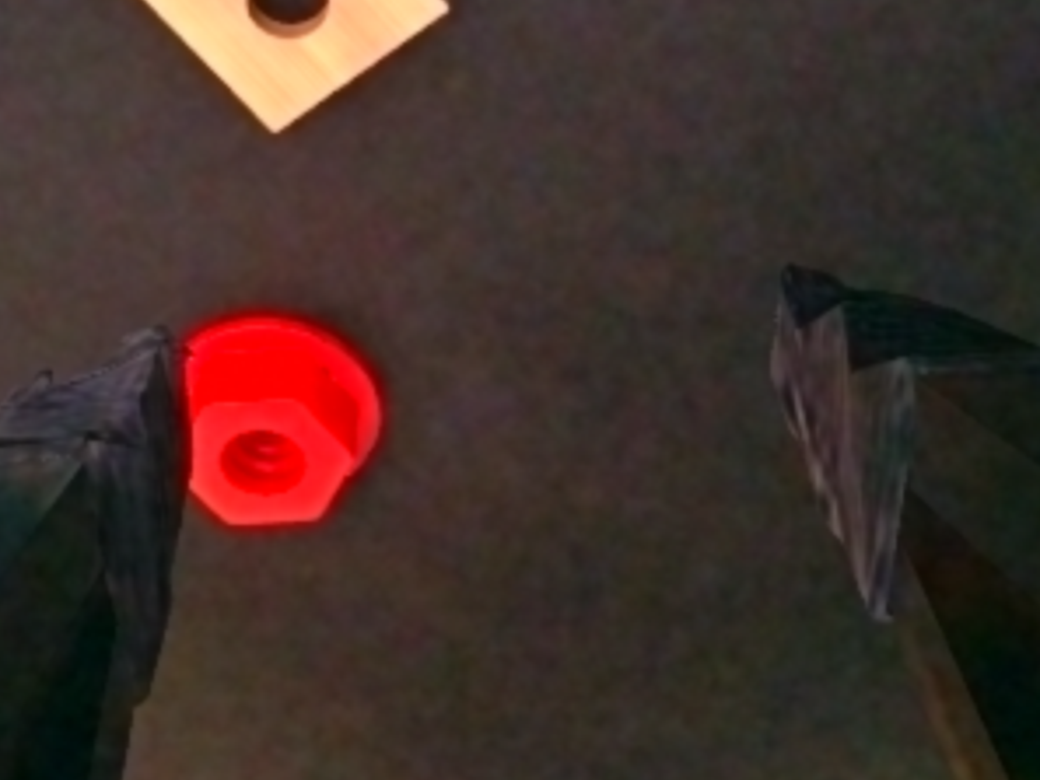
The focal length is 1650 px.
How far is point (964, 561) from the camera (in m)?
0.124
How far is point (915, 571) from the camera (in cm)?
12.4
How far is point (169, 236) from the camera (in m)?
0.237
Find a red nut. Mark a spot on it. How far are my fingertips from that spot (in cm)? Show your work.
Where the fingertips would meet: pixel (481, 334), depth ≈ 14.8 cm
Red nut: pixel (313, 369), depth ≈ 24.3 cm
Ahead = object depth − fingertip depth = 24.3 − 14.8 = 9.5 cm
Right of the fingertips ≈ -1.6 cm
Down from the fingertips ≈ 1.0 cm
Distance = √(ahead² + right² + down²) = √(9.5² + (-1.6)² + 1.0²) = 9.7 cm
